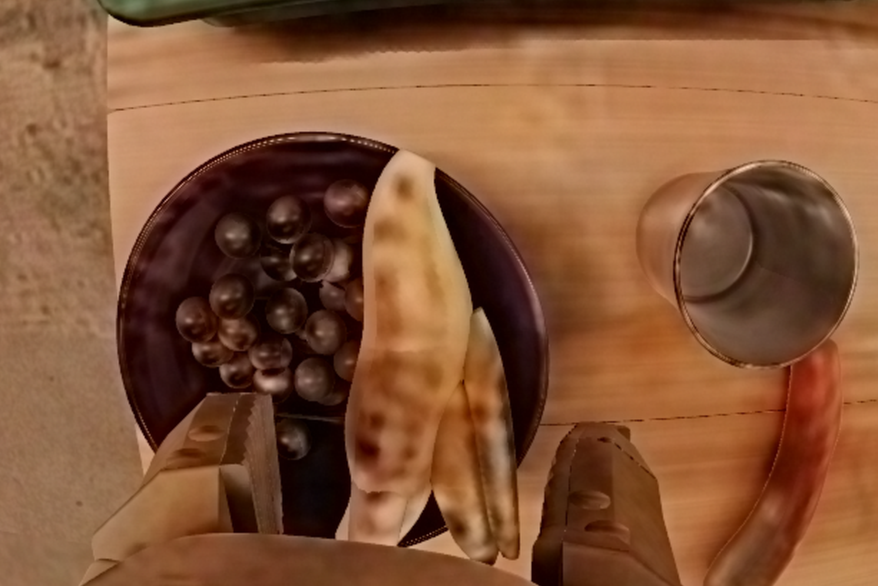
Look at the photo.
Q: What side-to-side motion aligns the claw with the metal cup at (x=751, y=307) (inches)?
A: The lateral shift required before the jaws line up with the metal cup at (x=751, y=307) is 5.2 inches to the right.
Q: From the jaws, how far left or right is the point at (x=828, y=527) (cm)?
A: The side-to-side move that centers the gripper on the point at (x=828, y=527) is 21.4 centimetres to the right.
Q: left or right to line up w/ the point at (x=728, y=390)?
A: The side of the gripper that the point at (x=728, y=390) is on is the right.
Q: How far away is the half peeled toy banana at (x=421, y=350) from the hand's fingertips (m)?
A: The distance separating the half peeled toy banana at (x=421, y=350) from the fingertips is 0.028 metres.
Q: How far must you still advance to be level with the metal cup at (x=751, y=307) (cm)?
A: Moving straight along its axis, the tool tip reaches the level of the metal cup at (x=751, y=307) after 7.9 centimetres.
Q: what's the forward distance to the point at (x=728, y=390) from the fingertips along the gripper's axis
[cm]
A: To be level with the point at (x=728, y=390), the gripper must still advance 11.0 centimetres.
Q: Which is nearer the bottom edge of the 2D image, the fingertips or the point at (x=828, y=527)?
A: The point at (x=828, y=527) is nearer the bottom of the 2D image than the fingertips.
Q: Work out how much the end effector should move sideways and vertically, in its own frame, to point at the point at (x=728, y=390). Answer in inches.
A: The in-plane displacement from the gripper axis to the point at (x=728, y=390) amounts to 5.4 inches to the right and 1.0 inches down.
